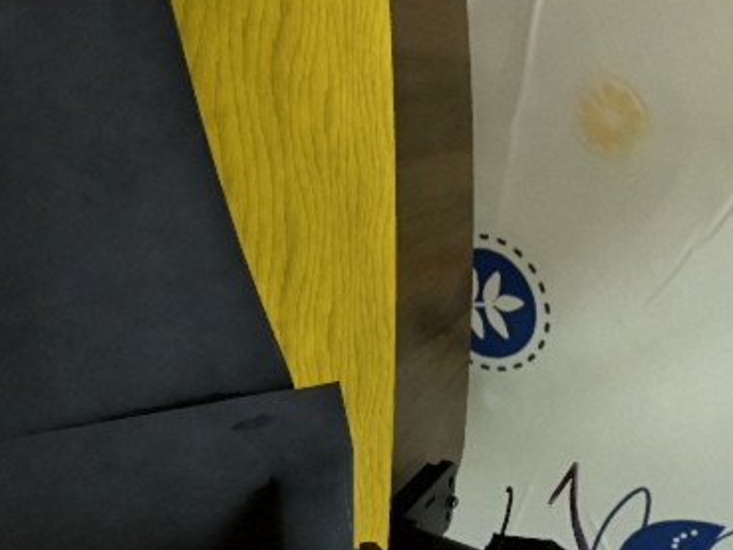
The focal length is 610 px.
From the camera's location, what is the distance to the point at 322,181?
169 millimetres

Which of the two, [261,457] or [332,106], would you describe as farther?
[332,106]

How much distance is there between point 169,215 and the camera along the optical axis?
0.08 metres

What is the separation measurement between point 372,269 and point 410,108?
0.24 meters

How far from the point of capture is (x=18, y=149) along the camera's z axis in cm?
6.7

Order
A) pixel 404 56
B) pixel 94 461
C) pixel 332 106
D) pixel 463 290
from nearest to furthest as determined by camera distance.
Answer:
pixel 94 461 → pixel 332 106 → pixel 404 56 → pixel 463 290

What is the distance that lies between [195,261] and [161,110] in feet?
0.07

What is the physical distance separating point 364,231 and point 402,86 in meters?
0.23

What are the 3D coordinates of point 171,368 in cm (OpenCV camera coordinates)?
(-2.6, 1.2, 7.7)

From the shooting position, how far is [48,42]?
0.227 ft

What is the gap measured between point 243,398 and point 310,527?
0.02 m

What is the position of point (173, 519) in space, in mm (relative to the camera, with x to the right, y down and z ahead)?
(-26, 34, 76)

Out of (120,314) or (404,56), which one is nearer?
(120,314)

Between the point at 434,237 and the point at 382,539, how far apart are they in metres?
0.27

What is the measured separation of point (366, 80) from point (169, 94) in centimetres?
11.2

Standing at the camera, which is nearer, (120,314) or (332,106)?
(120,314)

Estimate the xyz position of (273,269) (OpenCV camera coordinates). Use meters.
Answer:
(-0.024, -0.002, 0.155)

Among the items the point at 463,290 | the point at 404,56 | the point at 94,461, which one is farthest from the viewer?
the point at 463,290

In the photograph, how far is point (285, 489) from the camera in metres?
0.08

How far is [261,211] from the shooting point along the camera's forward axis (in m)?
0.15

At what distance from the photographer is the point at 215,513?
0.08 metres

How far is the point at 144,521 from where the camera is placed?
0.07 meters

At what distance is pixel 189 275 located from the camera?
7.9cm
